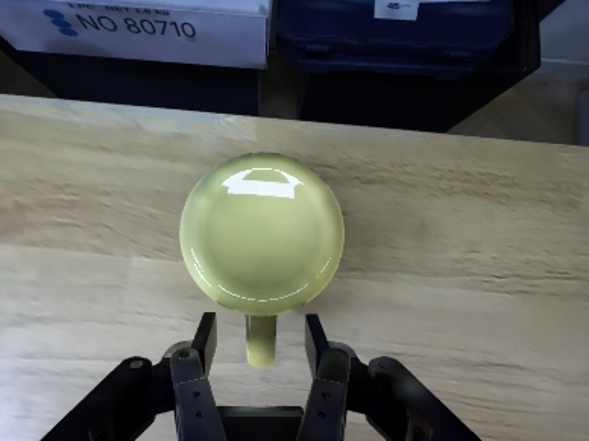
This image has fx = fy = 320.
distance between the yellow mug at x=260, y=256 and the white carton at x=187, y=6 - 40.9 centimeters.
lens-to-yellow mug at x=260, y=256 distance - 15.5 centimeters.
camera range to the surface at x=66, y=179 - 22.9 centimeters.
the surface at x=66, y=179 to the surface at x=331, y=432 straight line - 25.1 centimeters.
